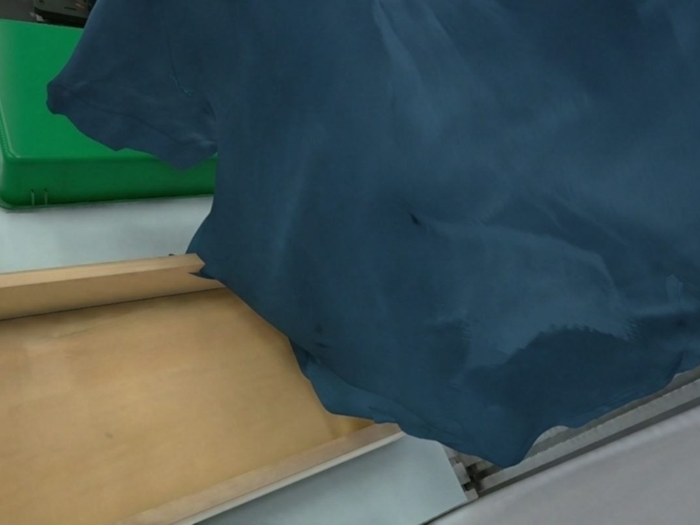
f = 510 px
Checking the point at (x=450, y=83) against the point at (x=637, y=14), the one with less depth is the point at (x=637, y=14).
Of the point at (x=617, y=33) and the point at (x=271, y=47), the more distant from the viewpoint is the point at (x=271, y=47).
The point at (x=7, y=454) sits 39 cm from the camera.
